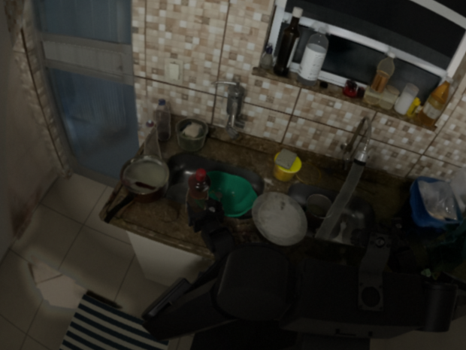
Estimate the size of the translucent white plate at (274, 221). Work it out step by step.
True size: about 22.5 cm
Edge pixels: (258, 197), (301, 240)
Size in pixels = sqrt((301 - 258)^2 + (240 - 197)^2) = 61 px
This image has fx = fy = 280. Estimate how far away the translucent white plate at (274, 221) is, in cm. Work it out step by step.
Depth = focal length * true size / size in pixels = 280 * 22.5 / 61 = 103.3 cm
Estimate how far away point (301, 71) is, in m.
0.975
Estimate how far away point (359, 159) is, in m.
0.900
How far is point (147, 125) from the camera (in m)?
0.968
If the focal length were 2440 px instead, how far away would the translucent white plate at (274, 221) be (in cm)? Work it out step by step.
Depth = focal length * true size / size in pixels = 2440 * 22.5 / 61 = 900.0 cm
